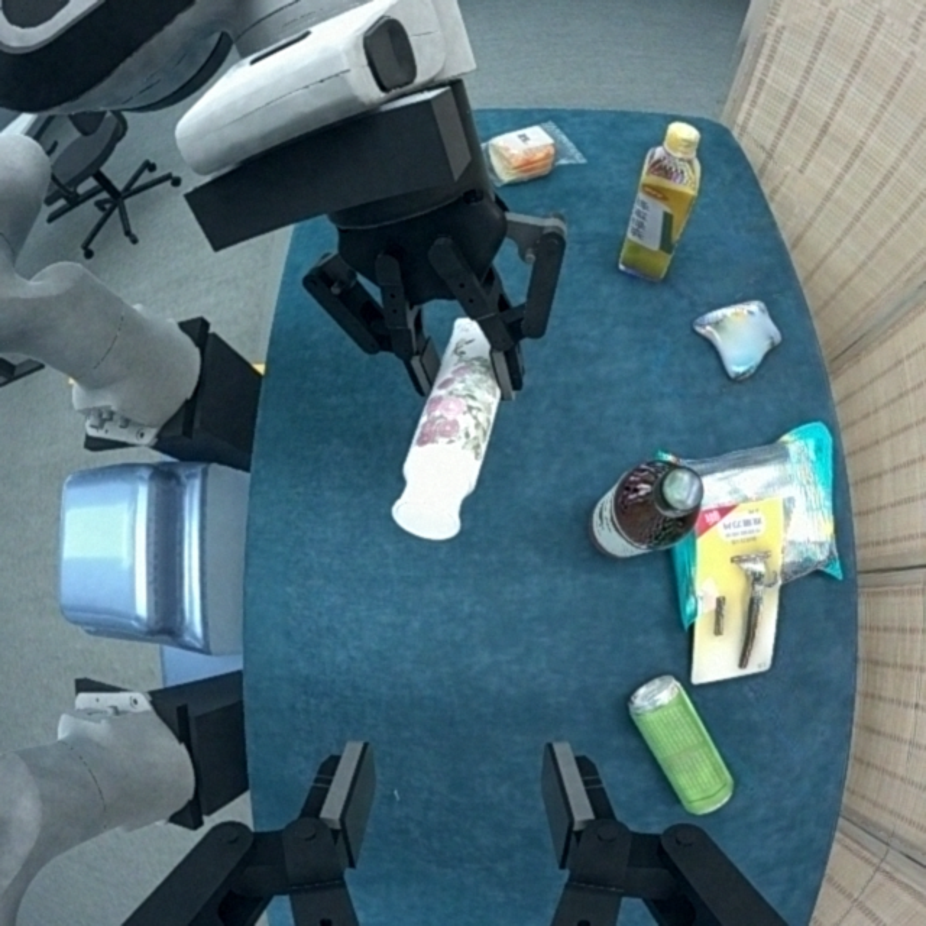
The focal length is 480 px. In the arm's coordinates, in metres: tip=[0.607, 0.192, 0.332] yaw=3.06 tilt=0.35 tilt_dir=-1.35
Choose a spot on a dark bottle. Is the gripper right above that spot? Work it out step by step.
Dark bottle: pixel (637, 528)
Spot straight below the gripper: (497, 643)
Offset right in the picture ≈ 0.103 m
Offset up in the picture ≈ 0.094 m
Picture right, in the arm's axes = (cos(yaw), sin(yaw)) = (cos(3.06), sin(3.06)) = (-0.997, 0.082)
Picture up, in the arm's axes = (-sin(yaw), cos(yaw)) = (-0.082, -0.997)
Move = offset right · picture right + offset up · picture up = 0.103 · (-0.997, 0.082) + 0.094 · (-0.082, -0.997) = (-0.110, -0.085) m
Goal = tip + move = (0.607, 0.192) + (-0.110, -0.085) = (0.497, 0.107) m
Length of the move = √((-0.110)² + (-0.085)²) = 0.139 m
Lined up (within 0.02 m)? 0.139 ≥ 0.02, so no
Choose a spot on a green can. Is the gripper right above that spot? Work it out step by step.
Green can: pixel (686, 737)
Spot straight below the gripper: (497, 643)
Offset right in the picture ≈ 0.175 m
Offset up in the picture ≈ -0.092 m
Picture right, in the arm's axes = (cos(yaw), sin(yaw)) = (cos(3.06), sin(3.06)) = (-0.997, 0.082)
Picture up, in the arm's axes = (-sin(yaw), cos(yaw)) = (-0.082, -0.997)
Move = offset right · picture right + offset up · picture up = 0.175 · (-0.997, 0.082) + (-0.092) · (-0.082, -0.997) = (-0.167, 0.106) m
Goal = tip + move = (0.607, 0.192) + (-0.167, 0.106) = (0.440, 0.298) m
Length of the move = √((-0.167)² + 0.106²) = 0.198 m
Lined up (within 0.02 m)? 0.198 ≥ 0.02, so no
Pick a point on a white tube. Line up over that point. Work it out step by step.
White tube: pixel (449, 455)
Spot straight below the gripper: (497, 643)
Offset right in the picture ≈ -0.011 m
Offset up in the picture ≈ 0.119 m
Picture right, in the arm's axes = (cos(yaw), sin(yaw)) = (cos(3.06), sin(3.06)) = (-0.997, 0.082)
Picture up, in the arm's axes = (-sin(yaw), cos(yaw)) = (-0.082, -0.997)
Move = offset right · picture right + offset up · picture up = -0.011 · (-0.997, 0.082) + 0.119 · (-0.082, -0.997) = (0.001, -0.120) m
Goal = tip + move = (0.607, 0.192) + (0.001, -0.120) = (0.608, 0.072) m
Length of the move = √(0.001² + (-0.120)²) = 0.120 m
Lined up before the move (within 0.02 m)? 0.120 ≥ 0.02, so no
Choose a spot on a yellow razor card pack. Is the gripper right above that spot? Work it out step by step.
Yellow razor card pack: pixel (750, 573)
Spot straight below the gripper: (497, 643)
Offset right in the picture ≈ 0.240 m
Offset up in the picture ≈ 0.055 m
Picture right, in the arm's axes = (cos(yaw), sin(yaw)) = (cos(3.06), sin(3.06)) = (-0.997, 0.082)
Picture up, in the arm's axes = (-sin(yaw), cos(yaw)) = (-0.082, -0.997)
Move = offset right · picture right + offset up · picture up = 0.240 · (-0.997, 0.082) + 0.055 · (-0.082, -0.997) = (-0.244, -0.035) m
Goal = tip + move = (0.607, 0.192) + (-0.244, -0.035) = (0.363, 0.157) m
Length of the move = √((-0.244)² + (-0.035)²) = 0.246 m
Lined up (within 0.02 m)? 0.246 ≥ 0.02, so no
